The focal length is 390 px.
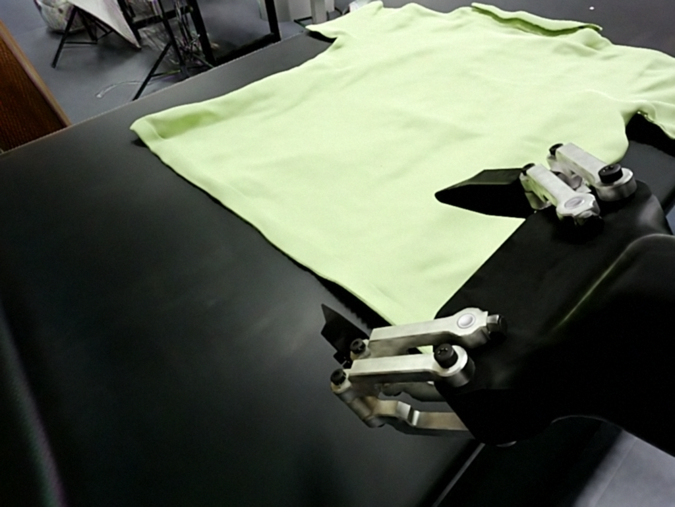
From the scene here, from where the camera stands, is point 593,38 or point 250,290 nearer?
point 250,290

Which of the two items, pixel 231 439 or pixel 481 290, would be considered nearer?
pixel 481 290

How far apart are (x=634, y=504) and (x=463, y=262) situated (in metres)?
0.577

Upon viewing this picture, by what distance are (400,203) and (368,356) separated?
24.1 cm

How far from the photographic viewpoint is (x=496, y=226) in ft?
1.101

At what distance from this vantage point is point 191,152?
43.7cm

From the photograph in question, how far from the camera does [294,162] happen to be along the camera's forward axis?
1.343 ft

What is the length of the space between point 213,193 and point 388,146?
0.630 ft

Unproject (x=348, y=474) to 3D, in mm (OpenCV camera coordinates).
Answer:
(6, 127, 222)

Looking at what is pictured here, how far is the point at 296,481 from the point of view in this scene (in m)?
0.222

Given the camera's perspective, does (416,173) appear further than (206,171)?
No

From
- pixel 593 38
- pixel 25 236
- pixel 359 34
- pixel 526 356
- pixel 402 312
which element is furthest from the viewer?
pixel 359 34

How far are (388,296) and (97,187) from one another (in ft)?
1.118

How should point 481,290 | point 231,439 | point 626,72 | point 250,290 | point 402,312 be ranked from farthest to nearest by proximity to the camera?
point 626,72
point 250,290
point 402,312
point 231,439
point 481,290

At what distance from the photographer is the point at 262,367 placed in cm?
26.9

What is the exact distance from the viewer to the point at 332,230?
1.136ft

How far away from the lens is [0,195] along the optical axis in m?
0.421

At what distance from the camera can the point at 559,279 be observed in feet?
0.362

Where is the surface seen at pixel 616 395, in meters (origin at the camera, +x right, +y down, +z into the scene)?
(0.060, 0.030, 0.082)

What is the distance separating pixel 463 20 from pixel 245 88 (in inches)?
15.19

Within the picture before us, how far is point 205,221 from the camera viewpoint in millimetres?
370

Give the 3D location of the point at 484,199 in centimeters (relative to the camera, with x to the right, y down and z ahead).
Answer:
(7.2, -2.7, 18.9)

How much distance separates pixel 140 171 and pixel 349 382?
1.307ft
